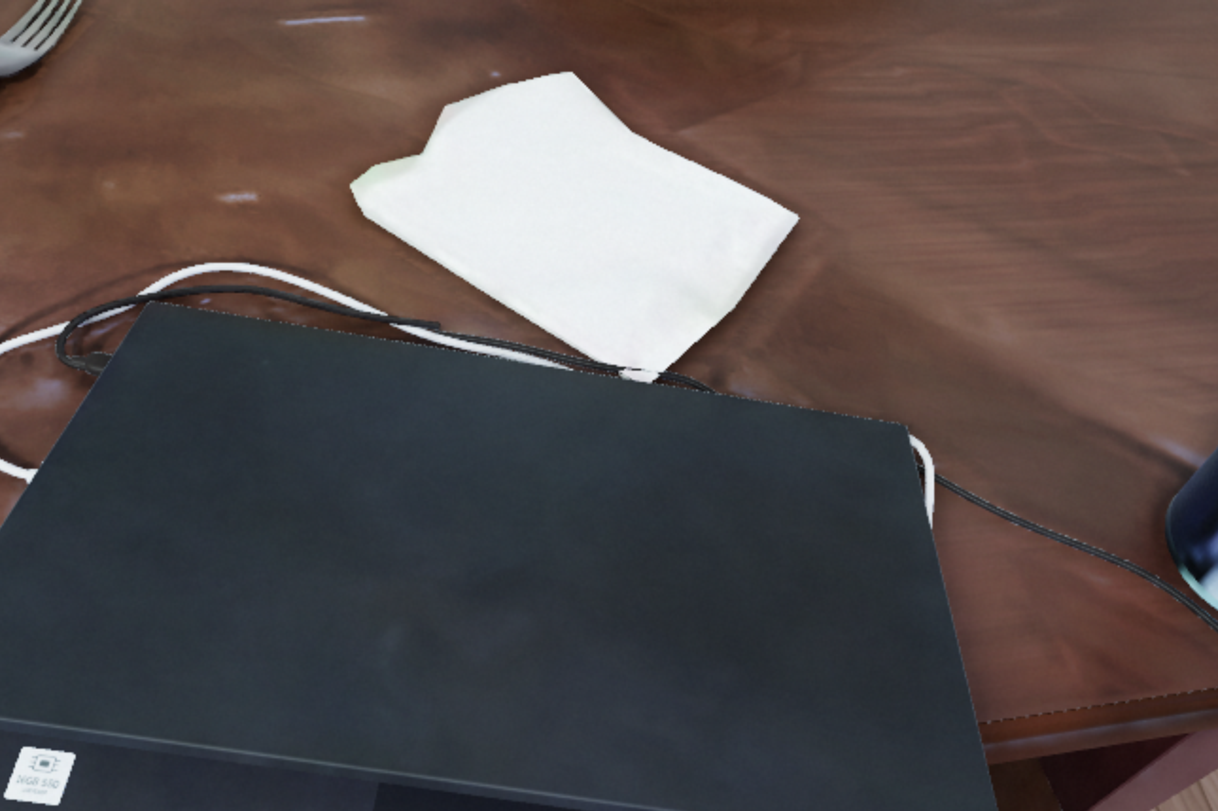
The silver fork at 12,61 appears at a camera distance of 25.6 in.
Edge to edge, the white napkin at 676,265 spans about 6.9 in.
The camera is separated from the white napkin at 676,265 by 25.2 in.
